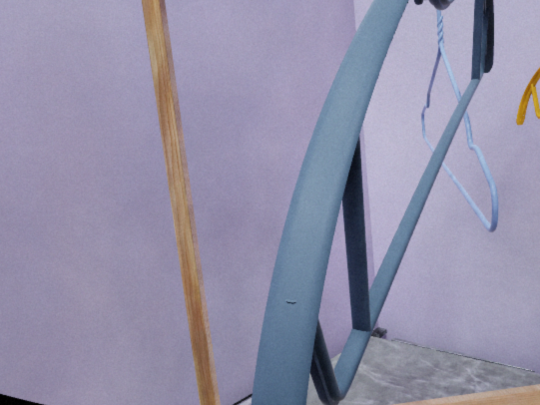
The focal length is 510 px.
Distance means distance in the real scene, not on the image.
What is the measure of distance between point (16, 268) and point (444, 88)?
679mm

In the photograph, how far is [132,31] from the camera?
63.2 cm

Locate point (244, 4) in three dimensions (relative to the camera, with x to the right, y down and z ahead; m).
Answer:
(-0.038, -0.287, 0.753)

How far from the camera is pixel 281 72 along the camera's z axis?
81.2 centimetres

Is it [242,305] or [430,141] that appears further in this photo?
[430,141]

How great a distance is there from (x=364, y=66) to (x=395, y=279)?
0.895 metres

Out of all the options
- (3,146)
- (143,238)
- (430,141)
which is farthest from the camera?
(430,141)

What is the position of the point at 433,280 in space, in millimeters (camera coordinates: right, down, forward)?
(292, 140, 909)

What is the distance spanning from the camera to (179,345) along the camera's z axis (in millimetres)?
698

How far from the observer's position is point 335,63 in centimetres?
90.4

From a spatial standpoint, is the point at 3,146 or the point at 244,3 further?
the point at 244,3

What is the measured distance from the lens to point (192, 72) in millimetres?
695

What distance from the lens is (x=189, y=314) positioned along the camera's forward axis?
0.472m

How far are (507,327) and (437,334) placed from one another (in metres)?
0.131

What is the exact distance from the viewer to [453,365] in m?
0.829

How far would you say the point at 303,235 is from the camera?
0.336 feet

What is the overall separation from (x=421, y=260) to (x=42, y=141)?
660 mm

